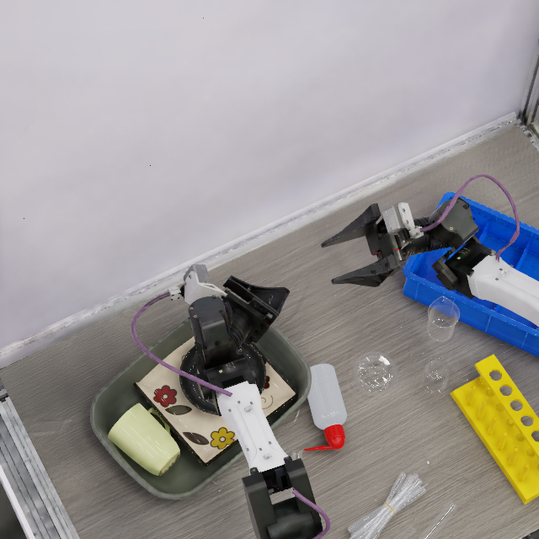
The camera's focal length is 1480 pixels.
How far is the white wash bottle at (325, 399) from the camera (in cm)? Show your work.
True size ≈ 11.0 cm
Edges: (316, 364), (332, 425)
Size in pixels = √((332 − 316)² + (425 − 364)²) = 63 px
Distance from the camera = focal length × true size ÷ size in pixels = 1480 × 11.0 ÷ 63 = 258.4 cm
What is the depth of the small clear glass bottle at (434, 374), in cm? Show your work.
True size ≈ 4.4 cm
Edges: (423, 372), (447, 377)
Size in pixels = √((447 − 423)² + (377 − 372)²) = 25 px
Distance from the camera = focal length × true size ÷ size in pixels = 1480 × 4.4 ÷ 25 = 260.5 cm
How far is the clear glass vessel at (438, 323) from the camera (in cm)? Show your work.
True size ≈ 8.1 cm
Edges: (432, 339), (449, 299)
Size in pixels = √((449 − 432)² + (339 − 299)²) = 43 px
Distance from the camera = focal length × true size ÷ size in pixels = 1480 × 8.1 ÷ 43 = 278.8 cm
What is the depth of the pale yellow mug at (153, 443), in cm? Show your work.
True size ≈ 12.2 cm
Edges: (122, 416), (174, 462)
Size in pixels = √((174 − 122)² + (462 − 416)²) = 69 px
Distance from the camera = focal length × true size ÷ size in pixels = 1480 × 12.2 ÷ 69 = 261.7 cm
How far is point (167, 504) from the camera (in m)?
2.516
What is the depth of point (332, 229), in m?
2.770
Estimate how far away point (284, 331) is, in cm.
267.0
